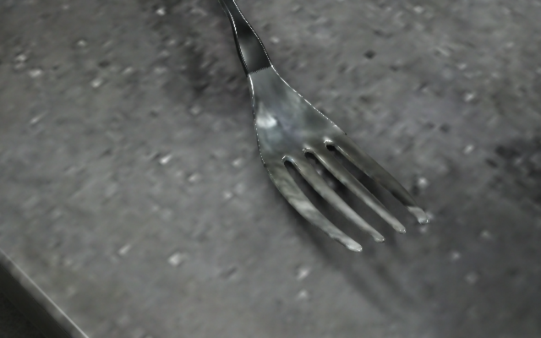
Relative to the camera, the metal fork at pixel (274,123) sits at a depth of 0.267 m.
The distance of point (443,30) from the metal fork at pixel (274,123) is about 0.064 m.
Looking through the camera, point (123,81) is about 0.279 m away.
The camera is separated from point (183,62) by 0.283 m.
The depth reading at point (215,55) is 0.284 m.
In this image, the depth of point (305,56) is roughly 0.284 m.
